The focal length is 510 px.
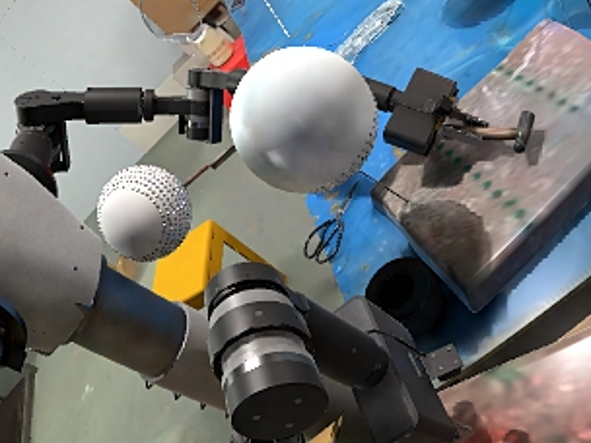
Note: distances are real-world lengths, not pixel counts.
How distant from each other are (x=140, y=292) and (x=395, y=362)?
24.85 inches

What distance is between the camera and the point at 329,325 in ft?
1.179

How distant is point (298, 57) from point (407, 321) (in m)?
0.398

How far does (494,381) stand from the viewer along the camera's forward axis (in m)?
0.536

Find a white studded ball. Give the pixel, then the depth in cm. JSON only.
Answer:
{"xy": [140, 220], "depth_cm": 95.2}

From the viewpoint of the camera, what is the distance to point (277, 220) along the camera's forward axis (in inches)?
96.66

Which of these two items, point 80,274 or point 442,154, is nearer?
point 80,274

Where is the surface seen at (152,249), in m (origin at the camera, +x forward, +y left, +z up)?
(0.988, 0.283, -0.056)

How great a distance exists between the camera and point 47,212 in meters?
0.797

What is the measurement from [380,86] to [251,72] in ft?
0.931

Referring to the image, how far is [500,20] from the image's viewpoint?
3.467ft

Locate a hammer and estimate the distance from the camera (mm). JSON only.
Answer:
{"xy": [504, 135], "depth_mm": 750}

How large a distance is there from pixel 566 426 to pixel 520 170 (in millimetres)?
427

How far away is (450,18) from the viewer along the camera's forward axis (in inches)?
46.83

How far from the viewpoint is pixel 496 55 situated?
3.299 feet

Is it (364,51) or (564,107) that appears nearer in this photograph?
(564,107)

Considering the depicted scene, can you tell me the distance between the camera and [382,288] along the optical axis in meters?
0.788

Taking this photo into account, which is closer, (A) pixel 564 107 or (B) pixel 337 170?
(B) pixel 337 170

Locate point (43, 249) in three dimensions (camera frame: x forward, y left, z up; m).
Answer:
(0.739, 0.395, -0.045)
